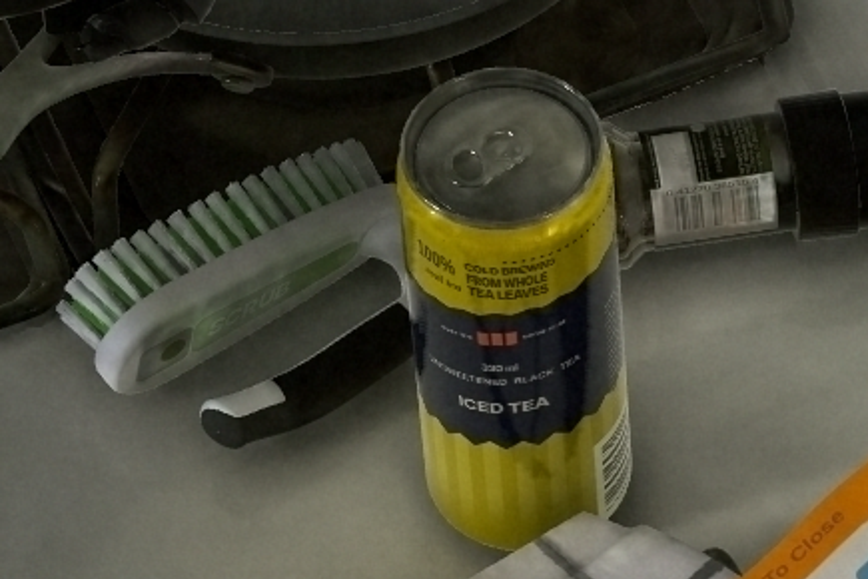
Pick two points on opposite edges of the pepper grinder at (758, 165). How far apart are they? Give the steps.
Physical size ≈ 3.4 cm
Edge pixels: (751, 114), (768, 233)
Size in the image = √((768 - 751)² + (233 - 114)²) = 120 px
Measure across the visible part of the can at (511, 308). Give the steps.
Physical size ≈ 5.7 cm
Edge pixels: (409, 316), (620, 300)
Size in the image = √((620 - 409)² + (316 - 300)²) = 212 px
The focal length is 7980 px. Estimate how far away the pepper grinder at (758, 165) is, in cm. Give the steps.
Distance = focal length · physical size / size in the image = 7980 · 3.4 / 120 = 226.1 cm
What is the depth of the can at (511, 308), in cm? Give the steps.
Distance = focal length · physical size / size in the image = 7980 · 5.7 / 212 = 214.6 cm
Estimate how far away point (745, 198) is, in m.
2.230
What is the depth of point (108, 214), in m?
2.239
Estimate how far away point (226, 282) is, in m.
2.204
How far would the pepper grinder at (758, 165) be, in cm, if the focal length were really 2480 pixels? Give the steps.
Distance = focal length · physical size / size in the image = 2480 · 3.4 / 120 = 70.3 cm
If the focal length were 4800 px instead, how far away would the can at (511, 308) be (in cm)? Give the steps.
Distance = focal length · physical size / size in the image = 4800 · 5.7 / 212 = 129.1 cm
